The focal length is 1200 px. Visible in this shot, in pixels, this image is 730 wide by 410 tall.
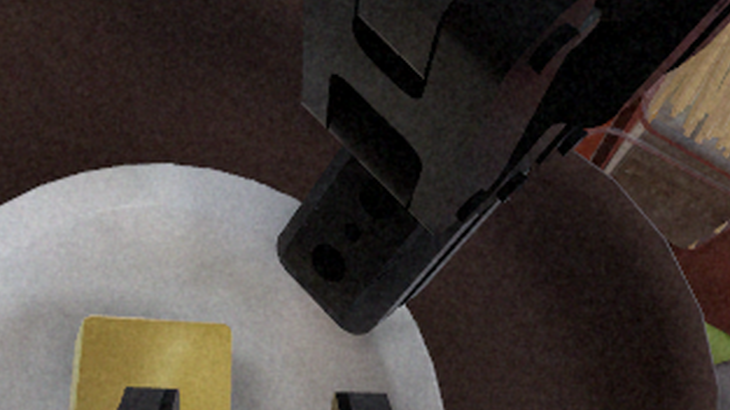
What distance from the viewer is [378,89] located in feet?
0.42

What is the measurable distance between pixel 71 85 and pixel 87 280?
0.07 meters

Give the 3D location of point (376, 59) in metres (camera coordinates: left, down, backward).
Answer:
(-0.001, -0.015, -0.123)

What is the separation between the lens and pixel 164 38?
276 millimetres

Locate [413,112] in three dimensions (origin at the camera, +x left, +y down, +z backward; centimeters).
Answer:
(-0.5, -0.9, -12.4)

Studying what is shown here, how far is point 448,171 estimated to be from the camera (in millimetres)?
129

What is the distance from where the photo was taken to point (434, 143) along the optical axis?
0.413ft

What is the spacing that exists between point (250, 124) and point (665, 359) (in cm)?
10.3

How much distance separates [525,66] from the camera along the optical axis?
0.11 m

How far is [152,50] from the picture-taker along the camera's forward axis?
0.906 ft

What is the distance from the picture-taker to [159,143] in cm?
26.8

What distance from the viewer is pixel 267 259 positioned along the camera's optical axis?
0.684ft

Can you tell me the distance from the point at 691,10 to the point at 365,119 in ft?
0.13

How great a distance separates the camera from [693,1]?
0.14 meters

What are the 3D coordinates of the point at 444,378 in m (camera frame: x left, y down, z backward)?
(-0.017, 0.037, -0.256)
